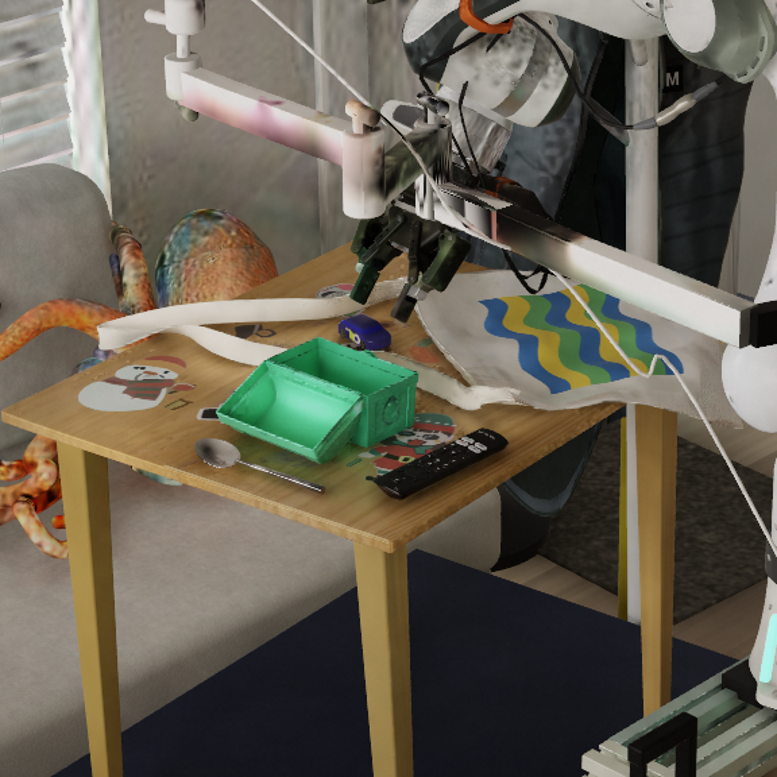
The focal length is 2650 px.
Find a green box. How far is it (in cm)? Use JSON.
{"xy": [319, 394], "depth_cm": 261.5}
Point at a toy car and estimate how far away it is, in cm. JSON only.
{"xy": [350, 327], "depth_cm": 283.5}
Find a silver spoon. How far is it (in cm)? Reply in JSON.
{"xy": [216, 453], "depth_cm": 258.3}
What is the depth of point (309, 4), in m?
4.27
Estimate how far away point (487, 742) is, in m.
3.10
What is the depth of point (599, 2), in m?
2.45
